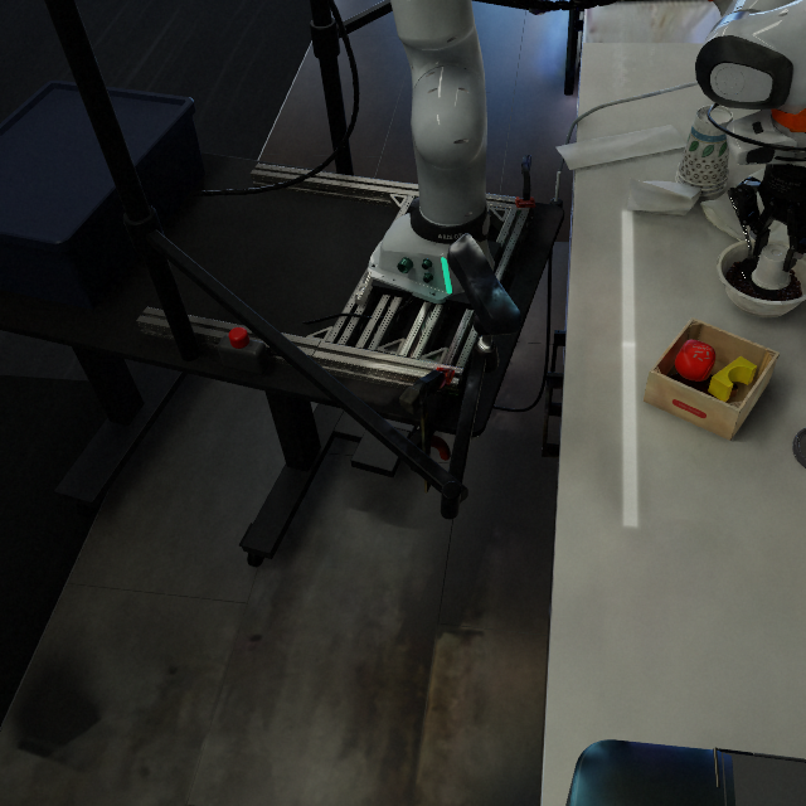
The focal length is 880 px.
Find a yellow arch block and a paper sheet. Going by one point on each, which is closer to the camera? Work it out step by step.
Yellow arch block: at (738, 369), depth ≈ 124.1 cm
Paper sheet: at (618, 150), depth ≈ 166.8 cm
Comparison: 124.1 < 166.8
Closer to the camera: yellow arch block
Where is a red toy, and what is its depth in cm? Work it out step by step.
Position in the image: (689, 357)
Edges: (688, 379), (702, 342)
Size in the image = sqrt((702 - 688)^2 + (379 - 342)^2) = 40 px
Real size ≈ 5.6 cm
Distance = focal length * real size / size in the image = 880 * 5.6 / 40 = 123.2 cm
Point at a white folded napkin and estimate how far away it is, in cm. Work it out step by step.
Position in the image: (652, 193)
Edges: (662, 215), (665, 181)
Size in the image = sqrt((665 - 662)^2 + (215 - 181)^2) = 34 px
Real size ≈ 5.9 cm
Distance = focal length * real size / size in the image = 880 * 5.9 / 34 = 152.7 cm
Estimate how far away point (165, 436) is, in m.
2.434
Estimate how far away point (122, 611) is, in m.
2.086
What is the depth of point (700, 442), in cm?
121.7
